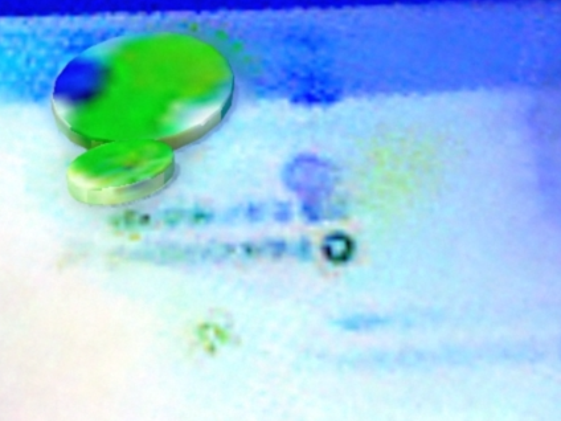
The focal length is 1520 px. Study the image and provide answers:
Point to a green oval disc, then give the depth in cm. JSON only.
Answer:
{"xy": [170, 76], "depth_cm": 45.5}

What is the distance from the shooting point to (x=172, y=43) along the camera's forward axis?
18.22 inches

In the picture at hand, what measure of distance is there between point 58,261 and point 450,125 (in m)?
0.12

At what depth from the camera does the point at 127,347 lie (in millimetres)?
412

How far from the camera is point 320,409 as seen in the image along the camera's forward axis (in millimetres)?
405

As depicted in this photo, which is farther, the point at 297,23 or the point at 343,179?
the point at 297,23

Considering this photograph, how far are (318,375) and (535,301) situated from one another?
2.61 inches

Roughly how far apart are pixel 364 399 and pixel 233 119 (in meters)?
0.10

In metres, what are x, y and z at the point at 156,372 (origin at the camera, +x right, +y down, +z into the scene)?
(-0.033, 0.043, 0.408)

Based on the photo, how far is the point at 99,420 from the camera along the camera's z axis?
15.74 inches

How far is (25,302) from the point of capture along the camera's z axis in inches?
16.48

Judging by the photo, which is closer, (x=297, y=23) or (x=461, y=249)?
(x=461, y=249)

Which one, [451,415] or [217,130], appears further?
[217,130]

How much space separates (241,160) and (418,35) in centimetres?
7.6

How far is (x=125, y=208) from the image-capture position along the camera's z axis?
0.44 m

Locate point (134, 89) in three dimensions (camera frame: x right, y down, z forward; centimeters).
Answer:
(-4.3, -3.6, 45.2)

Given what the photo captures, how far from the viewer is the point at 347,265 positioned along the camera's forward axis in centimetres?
43.1

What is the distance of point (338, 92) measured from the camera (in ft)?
1.53
